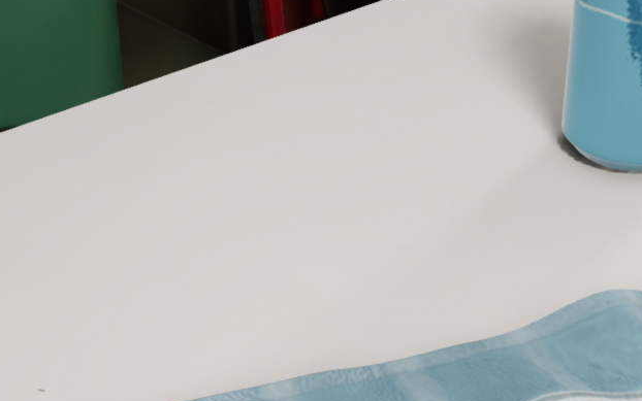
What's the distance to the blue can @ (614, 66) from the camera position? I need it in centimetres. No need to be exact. 58
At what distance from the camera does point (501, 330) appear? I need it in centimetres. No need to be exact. 51
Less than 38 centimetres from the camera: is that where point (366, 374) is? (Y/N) N
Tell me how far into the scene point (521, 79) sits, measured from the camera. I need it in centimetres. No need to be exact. 70
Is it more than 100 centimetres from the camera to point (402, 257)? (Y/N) N
